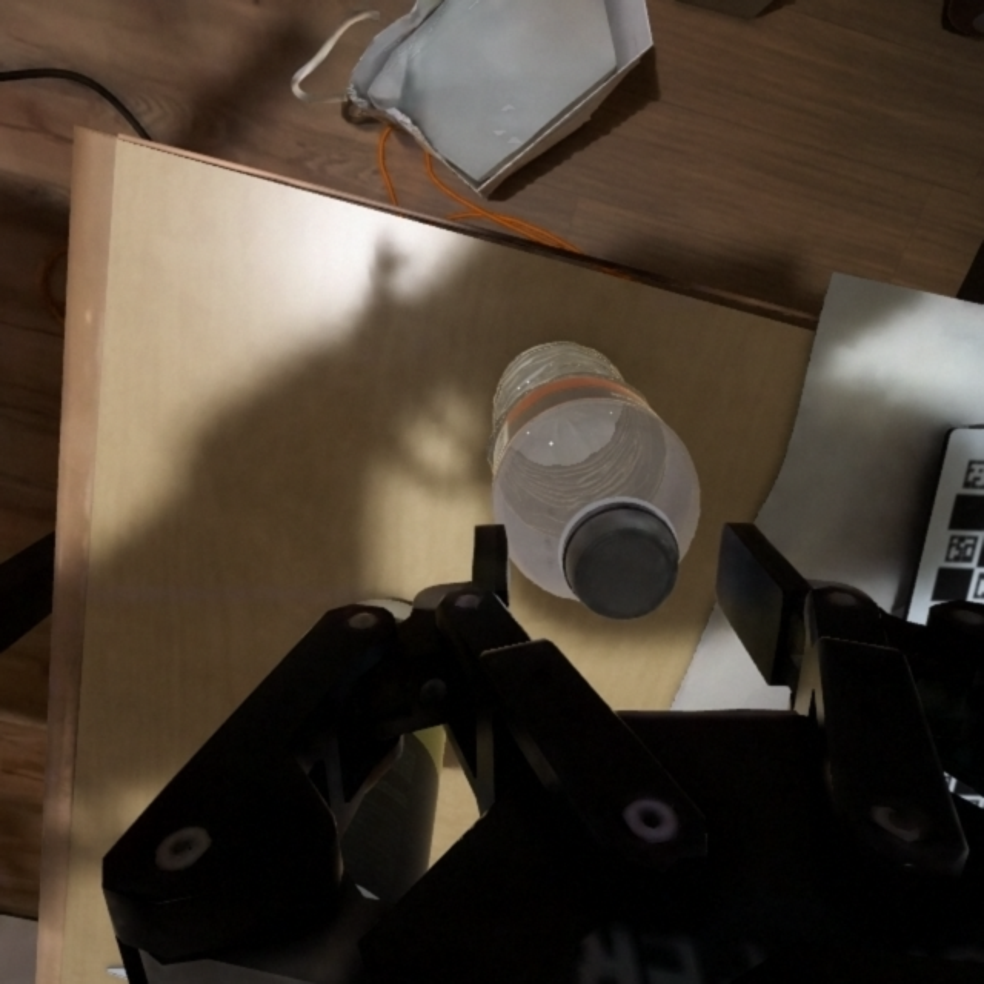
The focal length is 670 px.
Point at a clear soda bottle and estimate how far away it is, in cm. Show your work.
Position in the image: (543, 418)
Opposite edges: (492, 497), (673, 430)
Apparent size = √((673 − 492)² + (497 − 430)²) = 193 px
Real size ≈ 5.8 cm
Depth = focal length × real size / apparent size = 670 × 5.8 / 193 = 20.1 cm
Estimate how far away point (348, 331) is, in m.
0.34
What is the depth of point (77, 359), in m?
0.35
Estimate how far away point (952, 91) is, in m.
0.96
